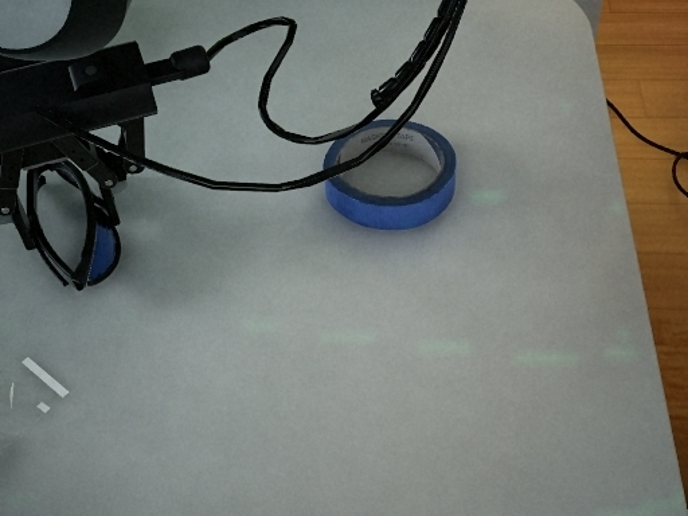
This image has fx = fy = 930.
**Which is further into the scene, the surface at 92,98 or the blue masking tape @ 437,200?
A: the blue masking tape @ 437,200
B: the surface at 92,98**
A

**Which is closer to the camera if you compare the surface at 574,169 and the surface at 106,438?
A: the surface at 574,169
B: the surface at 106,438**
B

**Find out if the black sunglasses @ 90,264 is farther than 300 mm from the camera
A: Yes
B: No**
A

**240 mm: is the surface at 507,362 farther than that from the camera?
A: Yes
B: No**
A

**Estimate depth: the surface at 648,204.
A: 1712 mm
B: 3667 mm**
A

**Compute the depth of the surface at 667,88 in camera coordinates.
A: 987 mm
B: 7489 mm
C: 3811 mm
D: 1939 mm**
D

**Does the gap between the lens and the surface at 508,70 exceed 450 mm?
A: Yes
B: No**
A

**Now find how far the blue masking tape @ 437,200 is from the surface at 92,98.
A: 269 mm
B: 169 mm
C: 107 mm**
A

